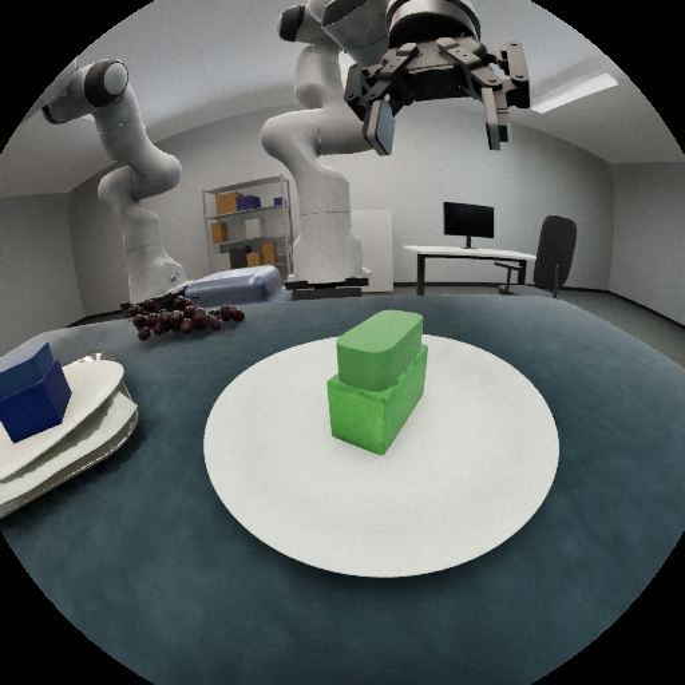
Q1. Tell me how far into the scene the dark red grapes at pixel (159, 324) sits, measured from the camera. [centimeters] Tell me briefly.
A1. Depth: 29.3 centimetres.

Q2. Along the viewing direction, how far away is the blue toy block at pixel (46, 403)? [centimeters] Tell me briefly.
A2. Close to 11.4 centimetres.

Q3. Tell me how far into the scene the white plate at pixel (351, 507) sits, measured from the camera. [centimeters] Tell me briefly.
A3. The camera is 9.8 centimetres from the white plate at pixel (351, 507).

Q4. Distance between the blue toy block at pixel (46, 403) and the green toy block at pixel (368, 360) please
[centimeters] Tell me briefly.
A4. Looks like 24.8 centimetres.

